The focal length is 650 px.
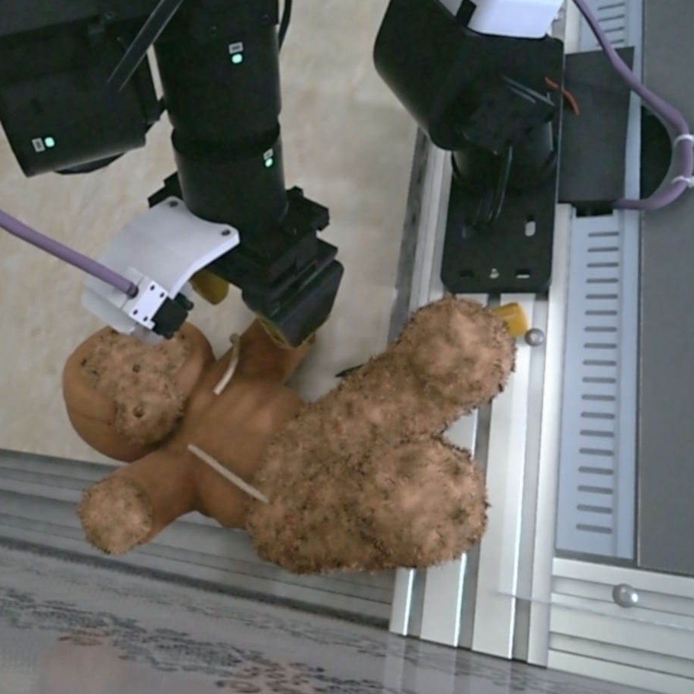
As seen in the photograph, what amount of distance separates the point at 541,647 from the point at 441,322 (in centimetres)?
18.9

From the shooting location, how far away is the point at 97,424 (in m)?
0.403

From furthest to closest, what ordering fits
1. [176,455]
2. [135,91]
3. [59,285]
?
1. [59,285]
2. [176,455]
3. [135,91]

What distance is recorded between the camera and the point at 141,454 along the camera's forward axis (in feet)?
1.374

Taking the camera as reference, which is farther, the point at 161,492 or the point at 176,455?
the point at 176,455

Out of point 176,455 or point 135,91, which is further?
point 176,455

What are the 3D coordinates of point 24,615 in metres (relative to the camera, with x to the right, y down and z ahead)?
(-0.120, 0.100, 0.231)

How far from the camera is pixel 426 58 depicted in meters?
0.339

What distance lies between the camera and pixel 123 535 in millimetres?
335

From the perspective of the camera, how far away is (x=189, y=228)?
1.105ft

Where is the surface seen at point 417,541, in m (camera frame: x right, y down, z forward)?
(0.029, 0.081, 0.275)

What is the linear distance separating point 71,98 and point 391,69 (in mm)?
183

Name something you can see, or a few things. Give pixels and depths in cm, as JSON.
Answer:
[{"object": "brown plush toy", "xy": [367, 508], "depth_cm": 27.9}]

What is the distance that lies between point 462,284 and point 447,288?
0.42 inches

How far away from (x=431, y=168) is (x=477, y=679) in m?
0.384

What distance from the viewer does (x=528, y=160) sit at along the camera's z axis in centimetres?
42.2

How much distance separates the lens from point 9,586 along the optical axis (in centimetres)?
29.5

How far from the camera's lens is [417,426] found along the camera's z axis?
360 mm
